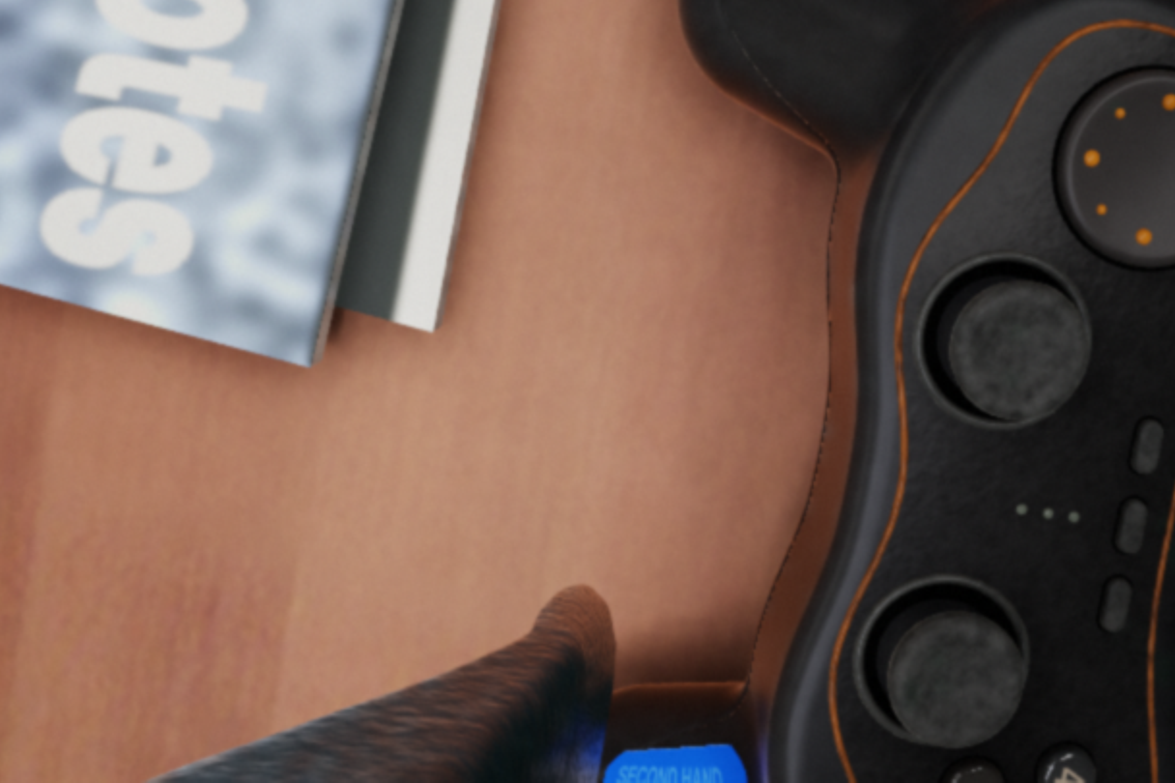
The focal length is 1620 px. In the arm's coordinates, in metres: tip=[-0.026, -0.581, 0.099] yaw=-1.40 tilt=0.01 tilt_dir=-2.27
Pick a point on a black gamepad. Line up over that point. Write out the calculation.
Black gamepad: pixel (1046, 403)
Spot straight below the gripper: (989, 590)
Error right in the picture: about 0.002 m
Error up in the picture: about 0.026 m
Picture right, in the arm's axes = (cos(yaw), sin(yaw)) = (cos(-1.40), sin(-1.40)) = (0.170, -0.985)
Picture up, in the arm's axes = (-sin(yaw), cos(yaw)) = (0.985, 0.170)
Move = error right * picture right + error up * picture up = 0.002 * (0.170, -0.985) + 0.026 * (0.985, 0.170) = (0.026, 0.002) m
Goal = tip + move = (-0.026, -0.581) + (0.026, 0.002) = (0.000, -0.579) m
Length of the move = sqrt(0.026^2 + 0.002^2) = 0.026 m
Lined up to begin with (within 0.02 m)? 0.026 >= 0.02, so no
